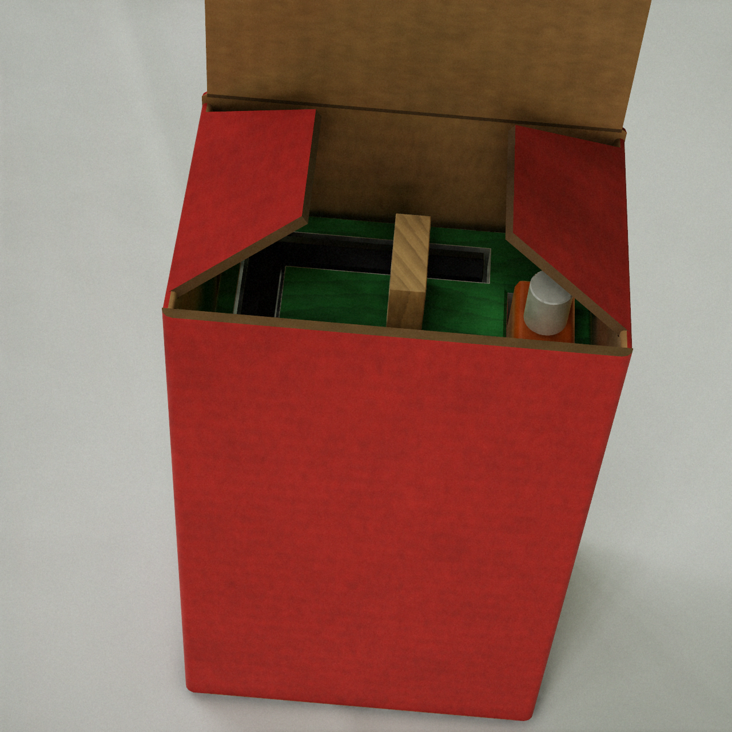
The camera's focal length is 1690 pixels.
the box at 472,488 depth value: 15.3 inches
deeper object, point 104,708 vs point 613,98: point 104,708
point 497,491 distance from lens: 15.3 inches
